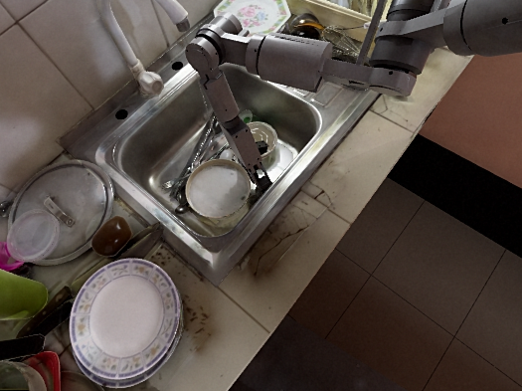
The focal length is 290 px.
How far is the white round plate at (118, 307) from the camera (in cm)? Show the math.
Real span: about 19.2 cm
Edges: (86, 281), (162, 357)
Span in the image = sqrt((162 - 86)^2 + (357 - 281)^2) = 107 px
Depth = focal length * real span / span in the image = 290 * 19.2 / 107 = 52.0 cm
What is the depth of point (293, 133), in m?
0.82
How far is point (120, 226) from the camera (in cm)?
56.3
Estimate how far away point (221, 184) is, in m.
0.74
